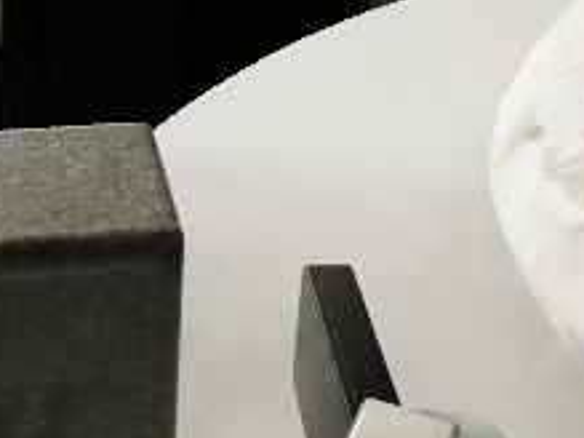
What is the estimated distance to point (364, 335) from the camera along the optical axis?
0.144 meters

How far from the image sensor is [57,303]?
0.488ft

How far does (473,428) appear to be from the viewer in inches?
5.37

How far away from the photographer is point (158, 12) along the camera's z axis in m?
1.047

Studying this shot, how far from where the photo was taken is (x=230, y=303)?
33.2 cm

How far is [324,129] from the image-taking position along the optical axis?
0.420 metres

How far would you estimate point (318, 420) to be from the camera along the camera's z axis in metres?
0.149

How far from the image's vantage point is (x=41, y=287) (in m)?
0.147

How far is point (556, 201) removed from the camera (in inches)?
11.56
